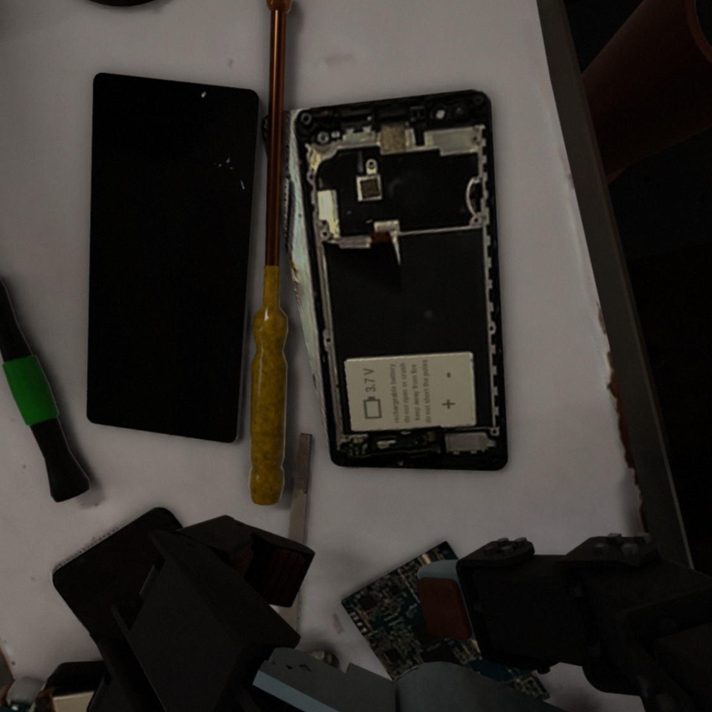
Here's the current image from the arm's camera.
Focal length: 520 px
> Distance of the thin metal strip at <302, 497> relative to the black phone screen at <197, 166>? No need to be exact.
I'd say 15 centimeters.
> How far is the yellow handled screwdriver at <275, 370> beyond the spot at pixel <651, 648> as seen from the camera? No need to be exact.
Close to 12 centimeters.
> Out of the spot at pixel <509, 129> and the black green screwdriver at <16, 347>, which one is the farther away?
The black green screwdriver at <16, 347>, I'd say.
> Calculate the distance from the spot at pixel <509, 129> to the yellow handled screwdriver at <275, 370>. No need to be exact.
13 centimeters or so.
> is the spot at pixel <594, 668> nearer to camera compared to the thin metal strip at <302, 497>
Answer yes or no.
yes
